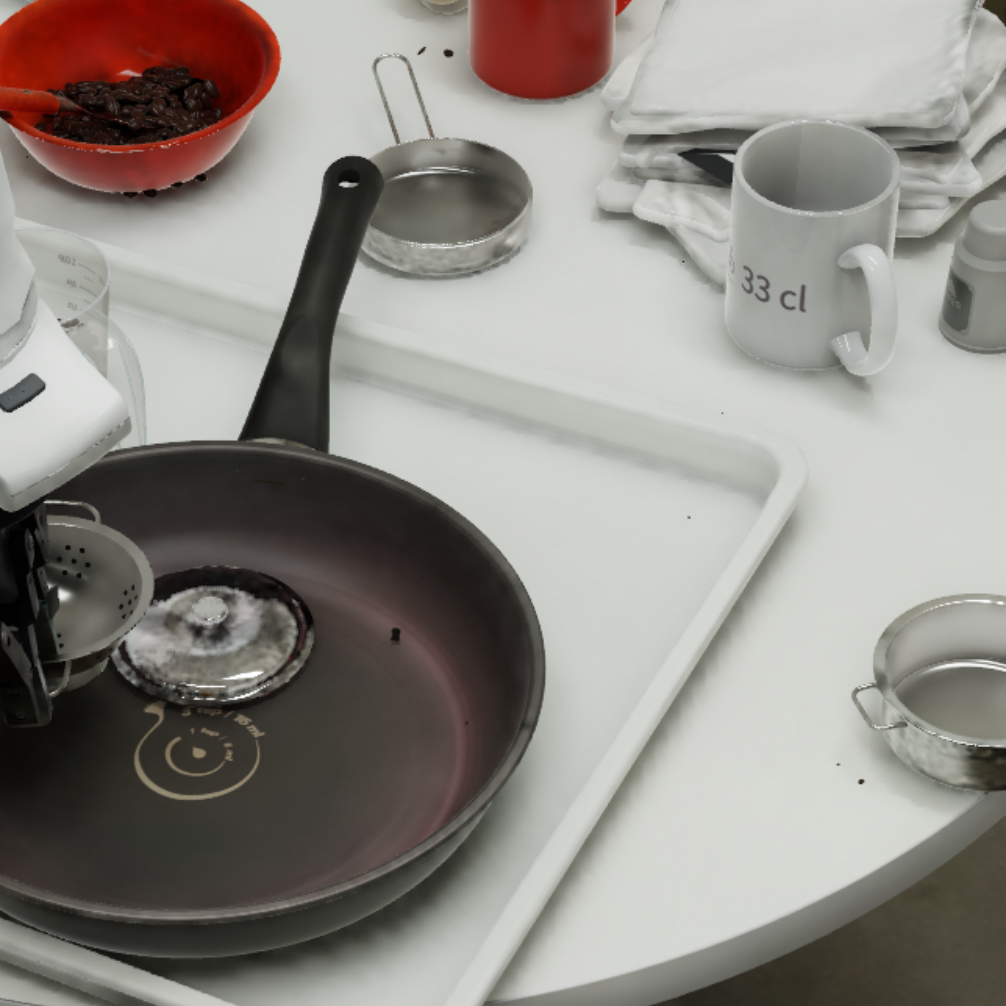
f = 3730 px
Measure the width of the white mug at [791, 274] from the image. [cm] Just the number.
8
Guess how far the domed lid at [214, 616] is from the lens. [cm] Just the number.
173
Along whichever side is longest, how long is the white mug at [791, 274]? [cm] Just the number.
13
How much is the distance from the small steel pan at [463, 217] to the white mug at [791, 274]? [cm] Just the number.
22
